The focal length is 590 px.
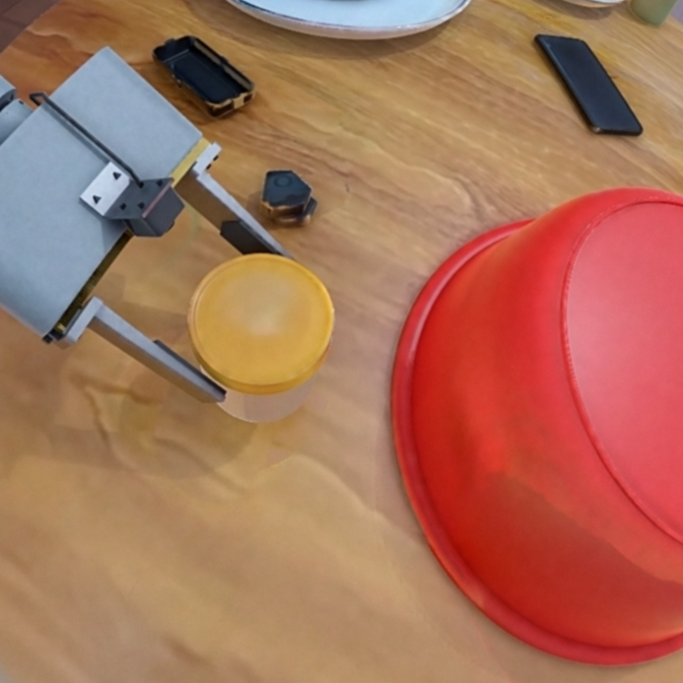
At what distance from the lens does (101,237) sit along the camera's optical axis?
0.288 m

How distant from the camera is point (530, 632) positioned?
359mm

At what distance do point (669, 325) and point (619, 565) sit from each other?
152 mm

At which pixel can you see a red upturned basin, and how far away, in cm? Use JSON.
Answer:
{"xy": [605, 413], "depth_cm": 29.9}

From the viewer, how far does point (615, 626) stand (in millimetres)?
328

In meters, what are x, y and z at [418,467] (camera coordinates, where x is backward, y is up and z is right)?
(-0.397, -0.087, 0.053)

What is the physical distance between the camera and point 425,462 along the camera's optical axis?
1.294 ft

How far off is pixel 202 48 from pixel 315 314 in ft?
1.194

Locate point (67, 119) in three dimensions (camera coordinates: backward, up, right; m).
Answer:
(-0.275, 0.119, -0.145)

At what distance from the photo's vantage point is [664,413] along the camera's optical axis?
1.003 feet

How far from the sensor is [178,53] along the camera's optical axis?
540mm

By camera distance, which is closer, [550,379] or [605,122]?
[550,379]

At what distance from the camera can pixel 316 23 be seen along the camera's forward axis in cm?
53.3

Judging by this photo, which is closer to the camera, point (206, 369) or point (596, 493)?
point (596, 493)

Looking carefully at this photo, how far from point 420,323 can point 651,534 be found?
23.1 centimetres

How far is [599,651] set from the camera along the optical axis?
0.358 m

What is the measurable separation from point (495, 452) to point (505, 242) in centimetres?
16.3

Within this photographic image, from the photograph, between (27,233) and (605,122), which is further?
(605,122)
